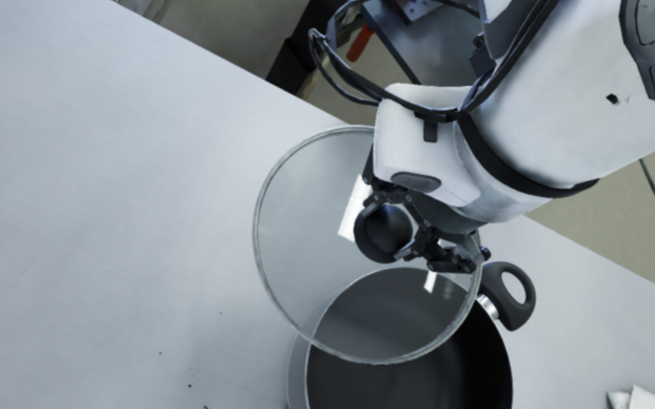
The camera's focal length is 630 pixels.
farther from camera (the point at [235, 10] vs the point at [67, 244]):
The point at [235, 10].
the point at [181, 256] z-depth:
73.0 cm.
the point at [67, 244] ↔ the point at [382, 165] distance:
44.3 cm.
